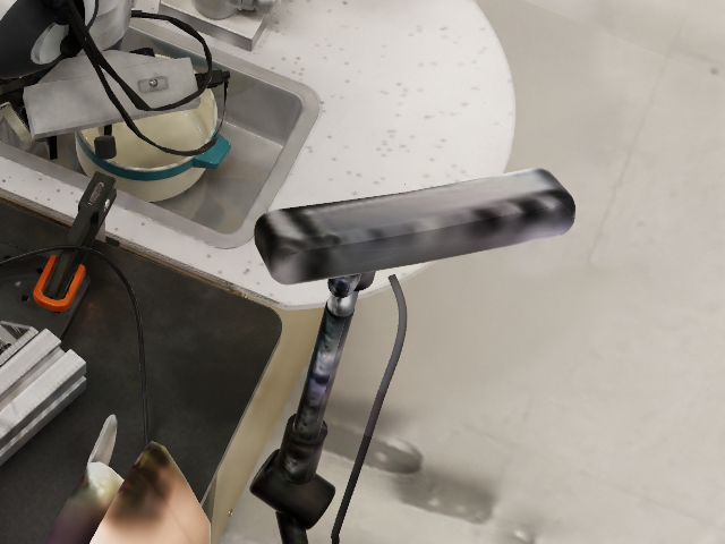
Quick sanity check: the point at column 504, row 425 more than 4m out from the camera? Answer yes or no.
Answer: no
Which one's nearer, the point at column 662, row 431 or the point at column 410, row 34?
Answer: the point at column 410, row 34
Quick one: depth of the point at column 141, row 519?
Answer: 1.26m
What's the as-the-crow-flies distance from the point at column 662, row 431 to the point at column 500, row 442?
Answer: 0.19m
